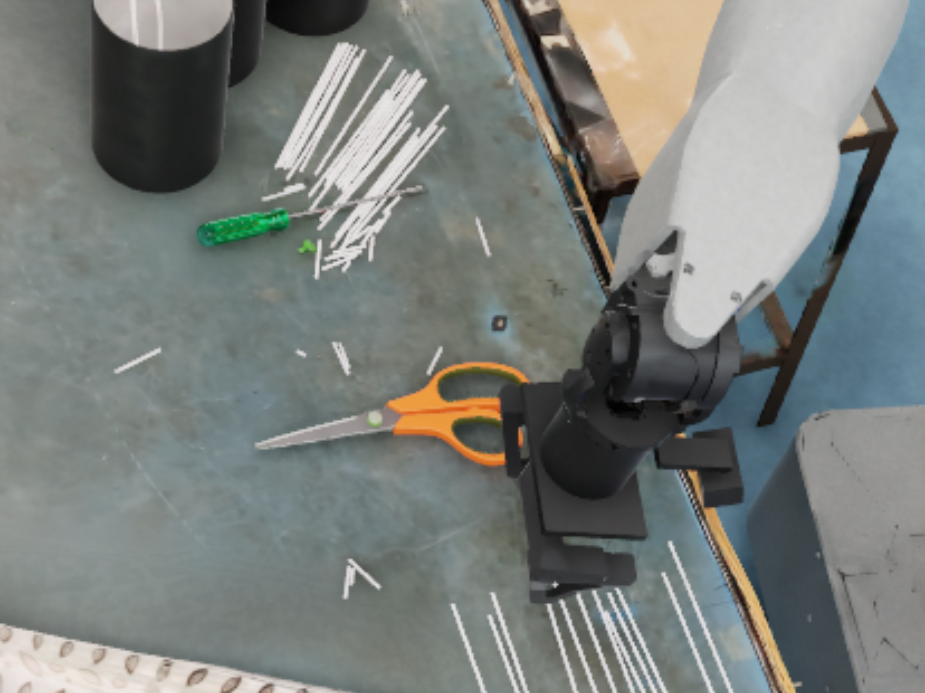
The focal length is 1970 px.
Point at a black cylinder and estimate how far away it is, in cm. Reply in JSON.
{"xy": [148, 27], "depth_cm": 141.0}
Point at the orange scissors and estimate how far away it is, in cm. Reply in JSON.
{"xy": [421, 416], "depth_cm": 136.5}
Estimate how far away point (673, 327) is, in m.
1.04
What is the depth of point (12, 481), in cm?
130.5
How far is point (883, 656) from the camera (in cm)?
201.2
